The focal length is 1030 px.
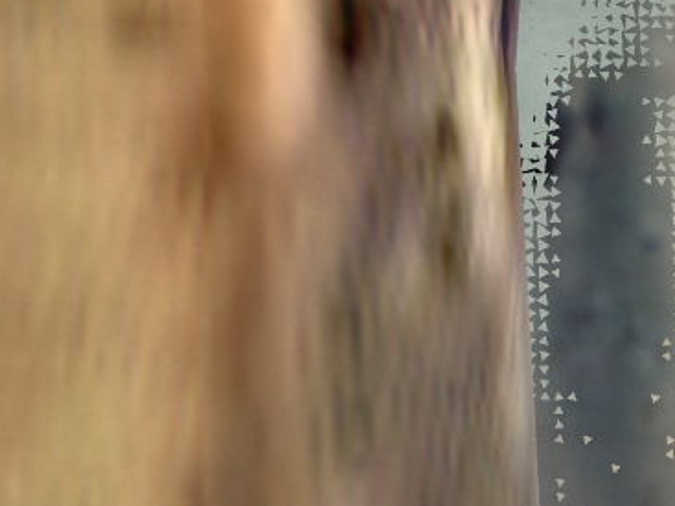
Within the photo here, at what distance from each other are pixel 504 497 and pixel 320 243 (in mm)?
25

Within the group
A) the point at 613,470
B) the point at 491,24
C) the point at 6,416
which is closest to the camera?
the point at 6,416

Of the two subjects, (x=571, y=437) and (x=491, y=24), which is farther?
(x=571, y=437)

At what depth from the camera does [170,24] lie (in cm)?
4.7

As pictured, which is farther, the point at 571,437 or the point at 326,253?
the point at 571,437

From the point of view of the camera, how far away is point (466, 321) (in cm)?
6.3

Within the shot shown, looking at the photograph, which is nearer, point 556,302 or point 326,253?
point 326,253

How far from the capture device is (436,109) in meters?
0.062

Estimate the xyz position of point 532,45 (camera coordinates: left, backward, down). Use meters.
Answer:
(-0.032, -0.170, -0.034)

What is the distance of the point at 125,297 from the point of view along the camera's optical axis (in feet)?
0.149

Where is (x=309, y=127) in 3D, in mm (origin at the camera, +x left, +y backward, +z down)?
(1, -50, -6)

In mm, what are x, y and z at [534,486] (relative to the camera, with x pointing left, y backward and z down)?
(-14, -73, 17)

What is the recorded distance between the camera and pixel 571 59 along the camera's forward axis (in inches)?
6.71

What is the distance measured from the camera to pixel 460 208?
0.063m

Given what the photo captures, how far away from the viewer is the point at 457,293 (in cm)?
6.2

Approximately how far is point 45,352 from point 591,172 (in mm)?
136

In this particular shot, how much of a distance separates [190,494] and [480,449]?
0.024 m

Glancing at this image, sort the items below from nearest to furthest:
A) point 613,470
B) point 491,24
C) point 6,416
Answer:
point 6,416 < point 491,24 < point 613,470

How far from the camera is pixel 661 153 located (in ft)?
0.555

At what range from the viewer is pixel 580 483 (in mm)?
163

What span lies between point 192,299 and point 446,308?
0.020m
